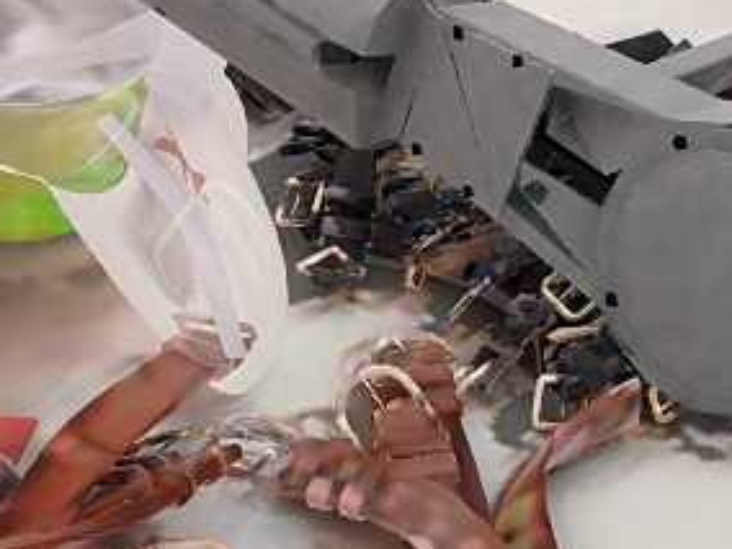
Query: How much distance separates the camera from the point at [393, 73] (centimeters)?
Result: approximately 44.8cm
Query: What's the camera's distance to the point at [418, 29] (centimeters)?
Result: approximately 44.0cm
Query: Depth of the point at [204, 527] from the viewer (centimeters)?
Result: approximately 79.4cm
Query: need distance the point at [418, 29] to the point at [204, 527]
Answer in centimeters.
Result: approximately 39.3cm
